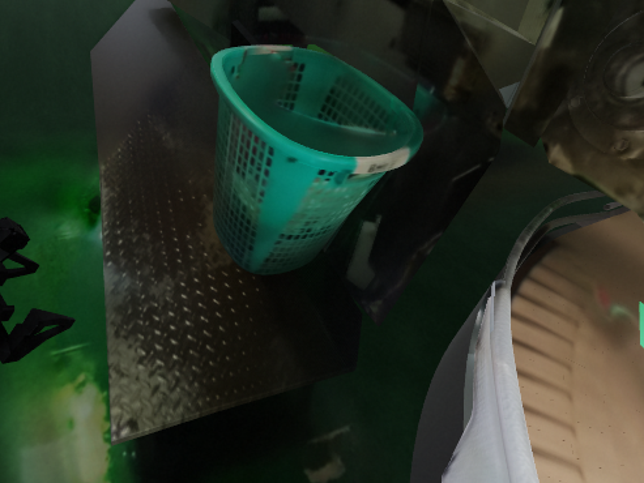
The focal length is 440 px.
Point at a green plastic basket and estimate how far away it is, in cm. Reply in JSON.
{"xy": [316, 140], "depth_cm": 122.8}
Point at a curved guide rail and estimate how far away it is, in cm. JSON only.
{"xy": [508, 400], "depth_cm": 34.4}
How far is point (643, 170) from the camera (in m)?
0.395
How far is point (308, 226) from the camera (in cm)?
79.5
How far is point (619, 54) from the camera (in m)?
0.361
